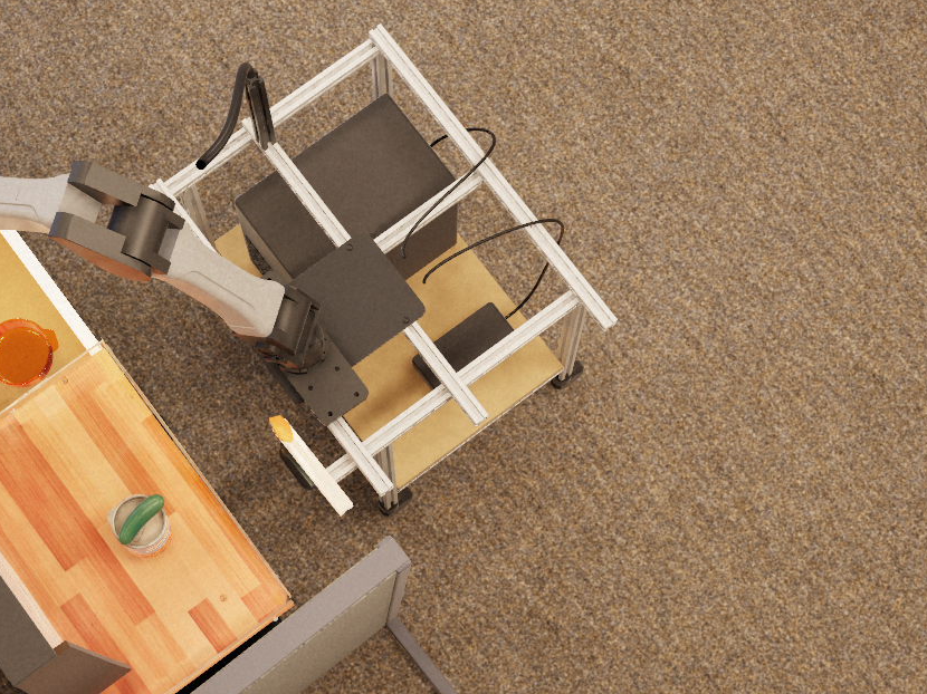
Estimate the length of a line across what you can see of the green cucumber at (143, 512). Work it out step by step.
True size ≈ 7.0 cm
Edge pixels: (119, 539), (160, 495)
Size in the image = √((160 − 119)² + (539 − 495)²) = 60 px
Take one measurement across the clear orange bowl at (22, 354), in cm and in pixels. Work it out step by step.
True size ≈ 8.7 cm
Edge pixels: (3, 383), (30, 320)
Size in the image = √((30 − 3)² + (383 − 320)²) = 69 px
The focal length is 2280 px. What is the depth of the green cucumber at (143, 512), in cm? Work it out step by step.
Depth = focal length × true size / size in the image = 2280 × 7.0 / 60 = 266.0 cm
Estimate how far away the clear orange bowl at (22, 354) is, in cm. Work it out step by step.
Depth = focal length × true size / size in the image = 2280 × 8.7 / 69 = 287.5 cm
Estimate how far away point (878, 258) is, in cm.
337.4
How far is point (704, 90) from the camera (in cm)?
344.1
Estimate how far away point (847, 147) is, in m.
3.42
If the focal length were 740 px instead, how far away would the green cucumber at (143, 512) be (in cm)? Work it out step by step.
Depth = focal length × true size / size in the image = 740 × 7.0 / 60 = 86.3 cm
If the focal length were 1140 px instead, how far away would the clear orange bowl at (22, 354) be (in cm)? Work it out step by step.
Depth = focal length × true size / size in the image = 1140 × 8.7 / 69 = 143.7 cm
